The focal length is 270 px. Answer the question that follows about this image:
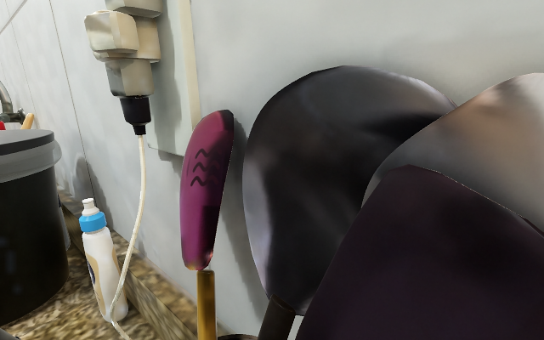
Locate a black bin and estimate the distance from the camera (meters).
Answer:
(11, 144), 0.316 meters

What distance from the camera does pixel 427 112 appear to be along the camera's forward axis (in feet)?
0.312

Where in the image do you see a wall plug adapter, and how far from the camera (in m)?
(129,54), 0.187 m

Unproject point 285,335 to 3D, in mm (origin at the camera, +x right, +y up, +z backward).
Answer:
(6, -72, -117)

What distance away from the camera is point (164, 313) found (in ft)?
0.933

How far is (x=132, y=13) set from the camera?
180 millimetres

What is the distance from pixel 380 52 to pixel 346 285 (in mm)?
91

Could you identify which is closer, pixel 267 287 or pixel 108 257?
pixel 267 287

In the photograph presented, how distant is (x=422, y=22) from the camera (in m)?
0.098

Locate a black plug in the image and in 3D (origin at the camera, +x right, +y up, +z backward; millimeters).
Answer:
(134, 106), at (-102, 47, -198)

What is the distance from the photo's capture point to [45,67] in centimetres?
48.0

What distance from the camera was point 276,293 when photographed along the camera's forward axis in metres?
0.123

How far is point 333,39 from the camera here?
0.400 feet

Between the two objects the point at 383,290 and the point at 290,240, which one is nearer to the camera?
the point at 383,290

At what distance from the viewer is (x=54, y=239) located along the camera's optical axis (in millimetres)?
399

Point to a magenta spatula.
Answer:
[195,207]

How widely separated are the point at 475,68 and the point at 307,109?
64 millimetres

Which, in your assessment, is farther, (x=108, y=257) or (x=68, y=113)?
(x=68, y=113)

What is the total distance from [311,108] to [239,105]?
0.063 meters

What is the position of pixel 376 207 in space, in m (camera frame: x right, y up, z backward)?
(0.032, -0.011, -0.080)

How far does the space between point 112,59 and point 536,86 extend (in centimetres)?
21.7
